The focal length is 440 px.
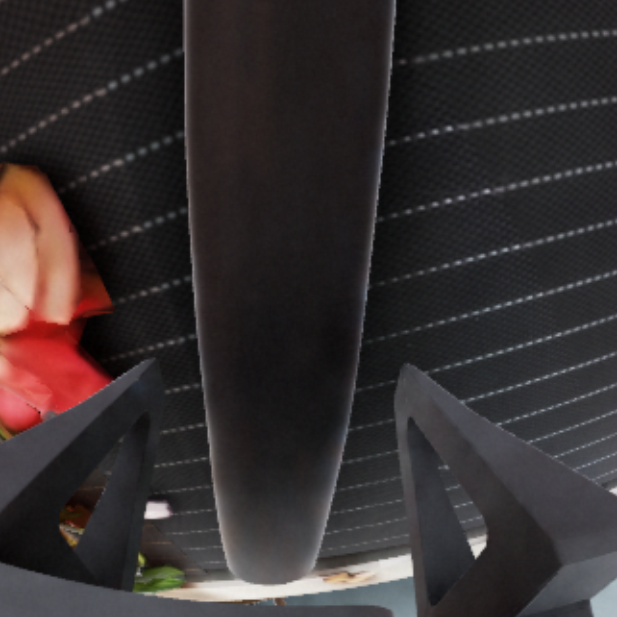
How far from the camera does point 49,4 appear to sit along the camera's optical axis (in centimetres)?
8.1

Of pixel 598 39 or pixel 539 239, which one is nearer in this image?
pixel 598 39

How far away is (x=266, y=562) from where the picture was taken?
6.55 inches

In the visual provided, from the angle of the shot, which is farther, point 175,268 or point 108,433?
point 175,268

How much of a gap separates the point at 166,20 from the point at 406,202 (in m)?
0.080

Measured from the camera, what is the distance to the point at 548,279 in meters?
0.131

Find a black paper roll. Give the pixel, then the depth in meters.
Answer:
(264, 47), 0.070 meters

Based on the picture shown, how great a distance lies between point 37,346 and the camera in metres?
0.122

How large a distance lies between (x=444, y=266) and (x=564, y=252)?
0.042 meters

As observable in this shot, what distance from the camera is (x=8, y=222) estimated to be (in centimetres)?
10.4

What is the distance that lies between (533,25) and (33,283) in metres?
0.154

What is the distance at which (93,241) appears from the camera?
0.120 meters

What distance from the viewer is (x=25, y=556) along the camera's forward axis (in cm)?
4.8

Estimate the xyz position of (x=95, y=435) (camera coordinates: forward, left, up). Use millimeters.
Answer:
(75, 41, -24)

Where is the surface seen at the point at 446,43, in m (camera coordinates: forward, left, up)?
(0.094, -0.036, 0.067)

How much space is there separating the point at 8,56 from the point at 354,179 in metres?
0.100

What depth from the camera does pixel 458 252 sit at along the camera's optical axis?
0.126m

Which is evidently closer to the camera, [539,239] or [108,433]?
[108,433]
